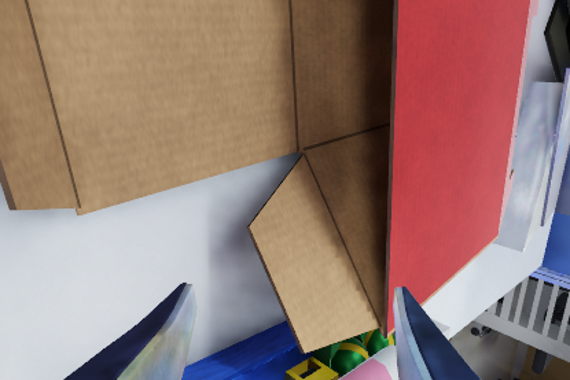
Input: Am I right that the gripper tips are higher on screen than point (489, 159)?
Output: no
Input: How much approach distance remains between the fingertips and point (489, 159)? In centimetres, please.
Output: 18.5
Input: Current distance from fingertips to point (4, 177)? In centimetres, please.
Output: 9.7
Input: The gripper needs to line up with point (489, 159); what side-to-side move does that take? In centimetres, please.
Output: right: 12.3
